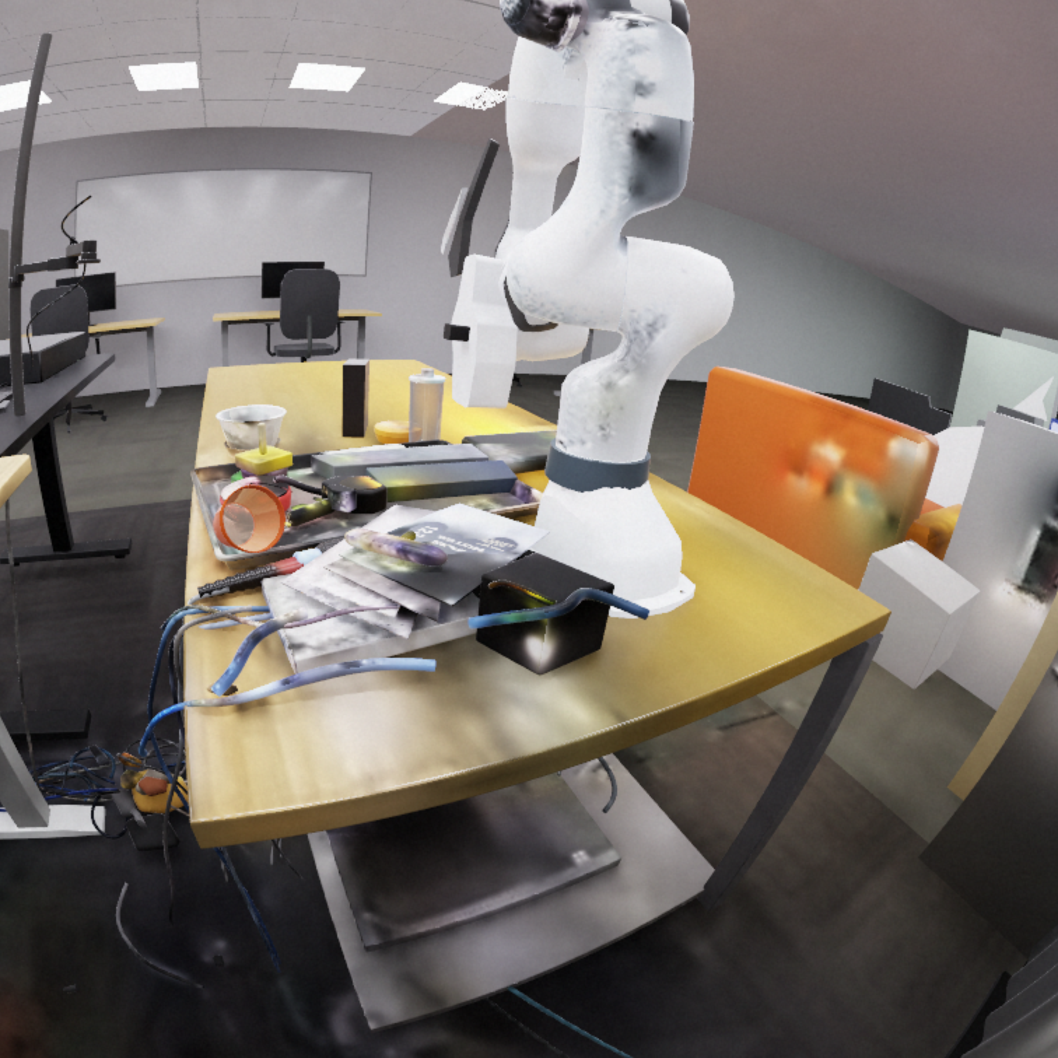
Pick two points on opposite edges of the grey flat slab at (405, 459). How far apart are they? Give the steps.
Physical span ≈ 29.0 cm
Endpoints: (311, 467), (484, 454)
Apparent span = √((484 - 311)² + (467 - 454)²) = 173 px
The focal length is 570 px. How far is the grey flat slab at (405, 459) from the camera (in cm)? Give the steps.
Distance = focal length · physical span / apparent span = 570 · 29.0 / 173 = 95.5 cm
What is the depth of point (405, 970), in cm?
72.7
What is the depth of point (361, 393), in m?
1.089
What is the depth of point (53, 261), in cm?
76.0
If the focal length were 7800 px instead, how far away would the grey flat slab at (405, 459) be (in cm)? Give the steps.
Distance = focal length · physical span / apparent span = 7800 · 29.0 / 173 = 1307.5 cm
